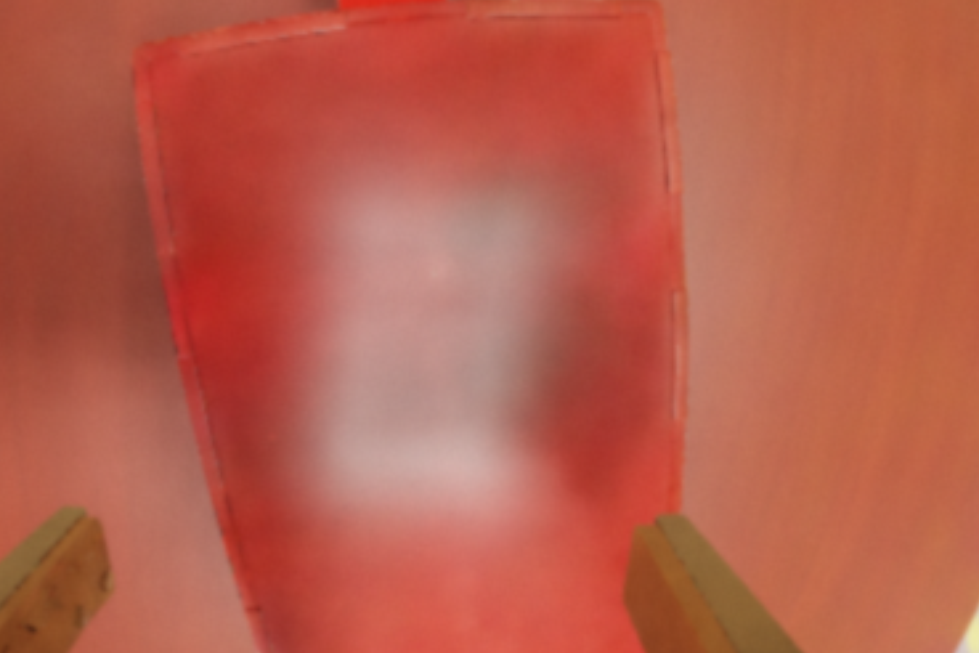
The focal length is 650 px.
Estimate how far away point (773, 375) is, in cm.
14.8
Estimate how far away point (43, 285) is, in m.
0.12
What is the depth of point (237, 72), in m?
0.08
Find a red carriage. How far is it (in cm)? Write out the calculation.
Position in the image: (436, 295)
Endpoints: (185, 394), (689, 331)
Size in the image = √((689 - 185)² + (394 - 331)²) = 508 px
Real size ≈ 7.4 cm
Distance = focal length × real size / size in the image = 650 × 7.4 / 508 = 9.5 cm
